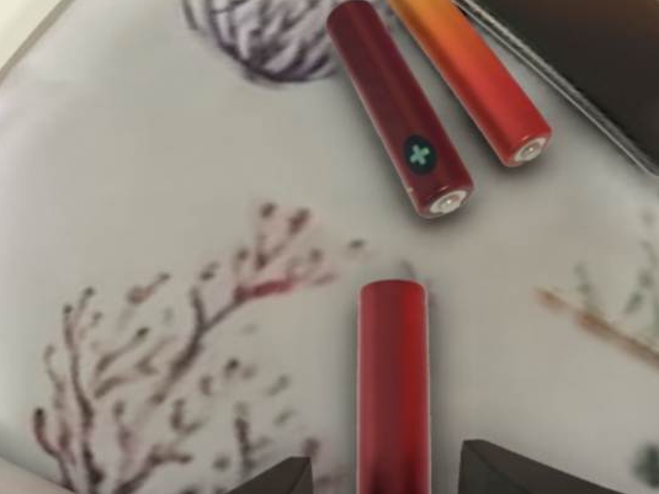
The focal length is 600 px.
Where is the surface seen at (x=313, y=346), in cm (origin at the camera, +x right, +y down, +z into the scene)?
(-0.3, 1.5, 9.2)

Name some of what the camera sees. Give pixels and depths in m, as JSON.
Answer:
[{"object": "orange battery", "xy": [503, 112], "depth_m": 0.093}, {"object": "dark red battery", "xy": [362, 54], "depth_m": 0.099}]

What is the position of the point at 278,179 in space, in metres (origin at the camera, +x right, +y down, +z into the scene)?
(-0.009, -0.012, 0.103)

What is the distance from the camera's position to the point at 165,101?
111 mm

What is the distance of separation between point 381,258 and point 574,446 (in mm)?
43

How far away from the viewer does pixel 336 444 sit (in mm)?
86

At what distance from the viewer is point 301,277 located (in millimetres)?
96

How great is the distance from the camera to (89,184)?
0.105 m

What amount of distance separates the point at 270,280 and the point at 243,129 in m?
0.030

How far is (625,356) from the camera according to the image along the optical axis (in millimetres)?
87

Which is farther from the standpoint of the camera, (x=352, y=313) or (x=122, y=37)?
(x=122, y=37)

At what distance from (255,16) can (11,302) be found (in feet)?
0.245

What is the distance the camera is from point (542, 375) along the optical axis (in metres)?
0.087

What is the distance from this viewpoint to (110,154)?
0.353ft

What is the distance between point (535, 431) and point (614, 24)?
7.7 cm

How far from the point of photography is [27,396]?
0.300ft

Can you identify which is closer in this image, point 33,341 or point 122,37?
point 33,341
